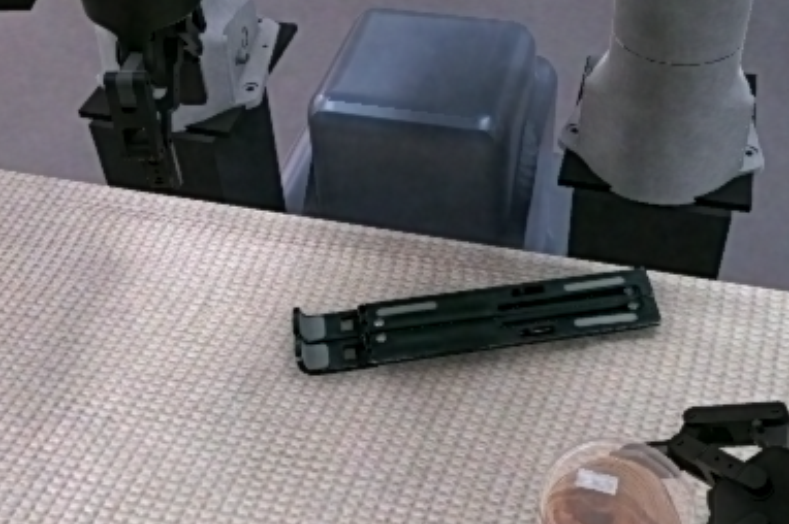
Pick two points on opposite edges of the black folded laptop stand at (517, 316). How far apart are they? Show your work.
True size ~ 28.9 cm
Opposite edges: (293, 343), (654, 301)
Size in the image = sqrt((654 - 293)**2 + (343 - 301)**2) = 363 px
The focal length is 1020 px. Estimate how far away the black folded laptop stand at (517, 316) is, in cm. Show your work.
Distance = focal length * true size / size in the image = 1020 * 28.9 / 363 = 81.2 cm
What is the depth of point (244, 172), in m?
1.115
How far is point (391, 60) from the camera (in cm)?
105.2
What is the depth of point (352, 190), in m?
1.065
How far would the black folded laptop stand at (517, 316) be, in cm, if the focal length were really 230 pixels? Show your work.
Distance = focal length * true size / size in the image = 230 * 28.9 / 363 = 18.3 cm
